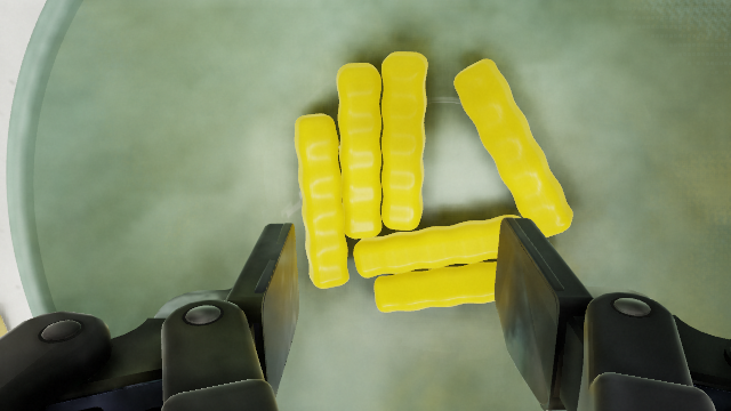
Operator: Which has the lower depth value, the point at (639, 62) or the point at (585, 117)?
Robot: The point at (639, 62) is closest.
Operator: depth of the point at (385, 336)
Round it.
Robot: The depth is 19 cm.
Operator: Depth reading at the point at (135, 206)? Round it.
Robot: Somewhere near 15 cm.
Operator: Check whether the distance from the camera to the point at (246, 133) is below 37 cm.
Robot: yes
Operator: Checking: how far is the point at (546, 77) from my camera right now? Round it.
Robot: About 16 cm from the camera.
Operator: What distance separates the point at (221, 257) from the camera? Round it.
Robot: About 17 cm.
